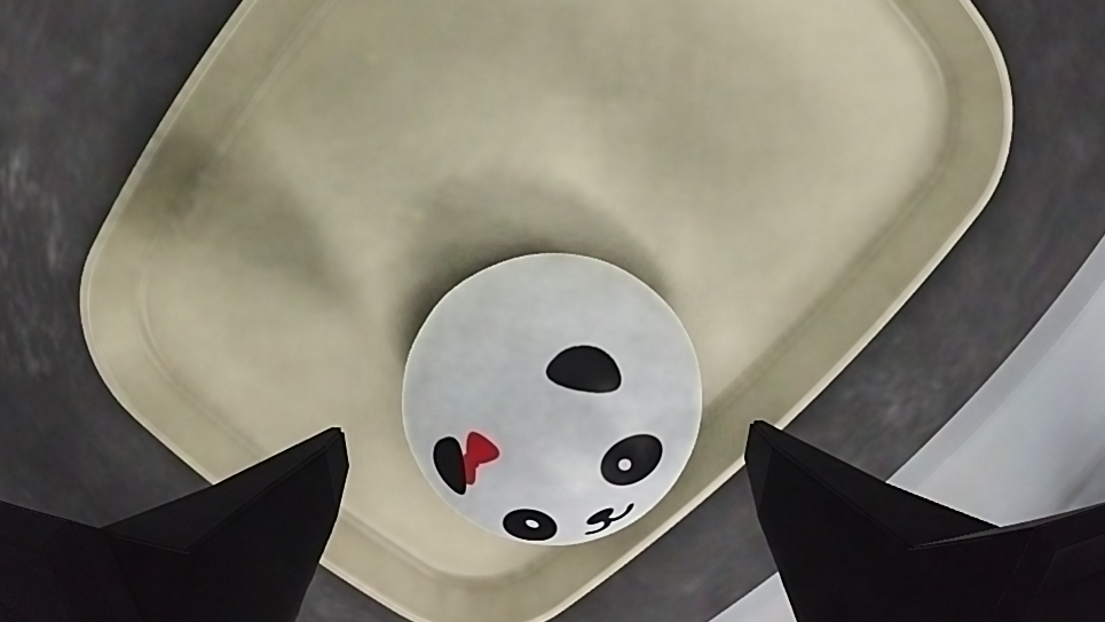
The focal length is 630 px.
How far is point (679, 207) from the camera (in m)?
0.15
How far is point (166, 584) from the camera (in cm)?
6.0
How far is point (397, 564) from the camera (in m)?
0.18
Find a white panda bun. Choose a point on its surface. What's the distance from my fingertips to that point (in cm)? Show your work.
Where the fingertips would meet: at (547, 454), depth ≈ 12.4 cm
White panda bun: at (577, 379), depth ≈ 11.4 cm
Ahead = object depth - fingertip depth = 11.4 - 12.4 = -1.0 cm
Right of the fingertips ≈ 0.5 cm
Down from the fingertips ≈ -1.7 cm
Total distance = sqrt(ahead^2 + right^2 + down^2) = sqrt((-1.0)^2 + 0.5^2 + (-1.7)^2) = 2.0 cm
